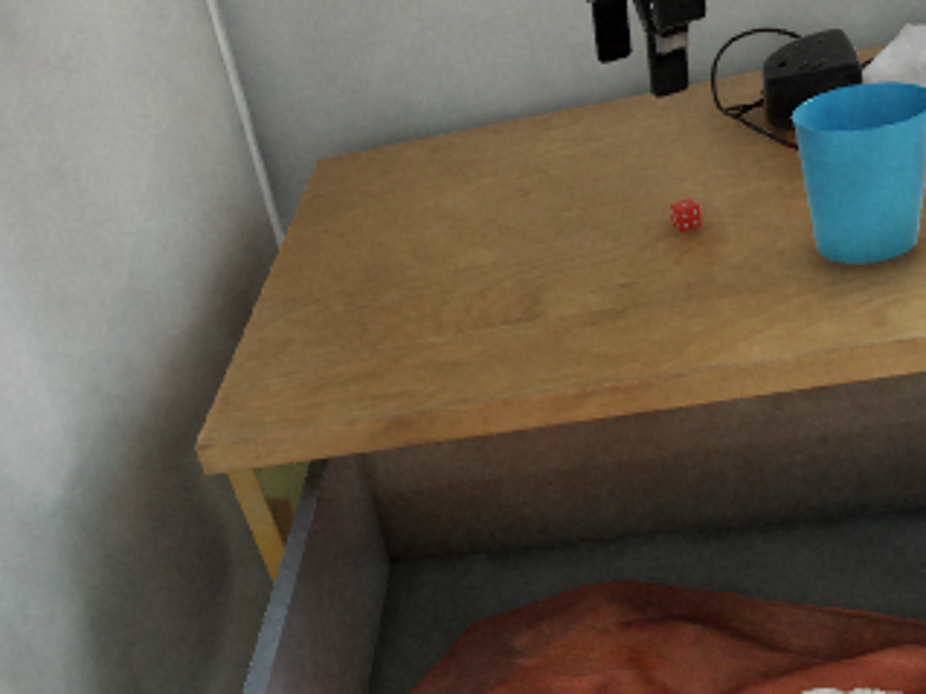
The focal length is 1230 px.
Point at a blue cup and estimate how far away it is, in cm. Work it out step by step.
Position in the image: (863, 172)
Edges: (860, 84), (891, 258)
Span in pixels = sqrt((891 - 860)**2 + (258 - 84)**2) = 177 px
Physical span ~ 10.5 cm
Distance = focal length * physical span / span in pixels = 1230 * 10.5 / 177 = 73.0 cm
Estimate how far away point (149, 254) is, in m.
0.909
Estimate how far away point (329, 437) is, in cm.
71.2
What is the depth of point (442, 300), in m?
0.811
